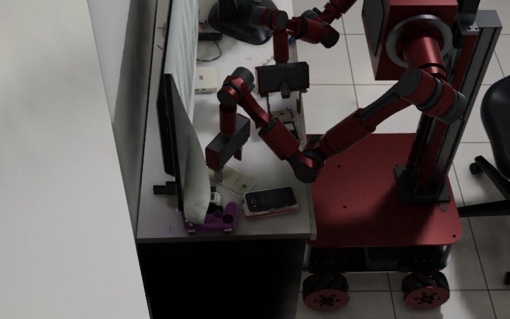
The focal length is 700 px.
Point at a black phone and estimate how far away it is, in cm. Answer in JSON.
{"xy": [255, 205], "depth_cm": 197.8}
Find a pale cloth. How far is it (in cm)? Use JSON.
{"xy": [194, 167], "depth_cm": 178.6}
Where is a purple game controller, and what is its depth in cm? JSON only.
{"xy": [217, 217], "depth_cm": 193.7}
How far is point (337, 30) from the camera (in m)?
3.781
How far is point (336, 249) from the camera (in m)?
2.709
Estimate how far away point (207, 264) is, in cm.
207.2
